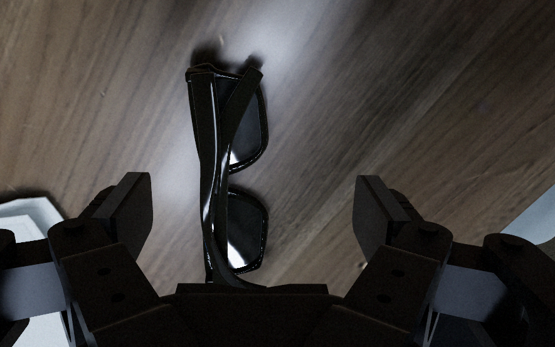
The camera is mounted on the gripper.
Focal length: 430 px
As for the surface at (420,223) and the black glasses at (227,138), the farther away is the black glasses at (227,138).
Along the camera's viewing axis, the surface at (125,147) is 0.24 m out.
The camera is separated from the surface at (60,144) by 0.24 m.
